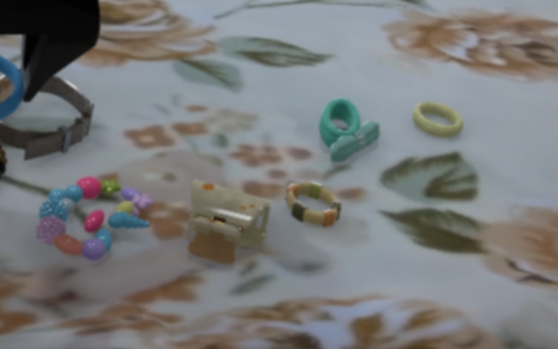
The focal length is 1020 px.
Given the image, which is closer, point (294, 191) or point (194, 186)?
point (194, 186)

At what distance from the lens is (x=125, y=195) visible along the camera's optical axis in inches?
20.22

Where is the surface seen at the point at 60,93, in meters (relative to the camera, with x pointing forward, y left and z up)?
(0.585, 0.125, 0.046)

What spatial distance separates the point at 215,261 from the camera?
0.486 m

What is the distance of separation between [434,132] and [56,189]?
0.235m

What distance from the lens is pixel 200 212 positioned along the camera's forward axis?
0.487 meters

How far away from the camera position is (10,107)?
0.446 metres

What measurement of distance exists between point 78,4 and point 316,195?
19.6cm

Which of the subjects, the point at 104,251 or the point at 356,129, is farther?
the point at 356,129

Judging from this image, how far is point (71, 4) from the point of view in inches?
15.19

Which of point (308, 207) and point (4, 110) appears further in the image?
point (308, 207)

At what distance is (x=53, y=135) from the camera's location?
53.5 centimetres

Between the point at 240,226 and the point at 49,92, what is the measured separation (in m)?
0.170

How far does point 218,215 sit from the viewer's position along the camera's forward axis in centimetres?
48.6

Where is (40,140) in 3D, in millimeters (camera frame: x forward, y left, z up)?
(530, 123, 18)

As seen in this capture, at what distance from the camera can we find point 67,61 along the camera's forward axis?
41.6cm

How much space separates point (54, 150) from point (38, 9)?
16.8 centimetres
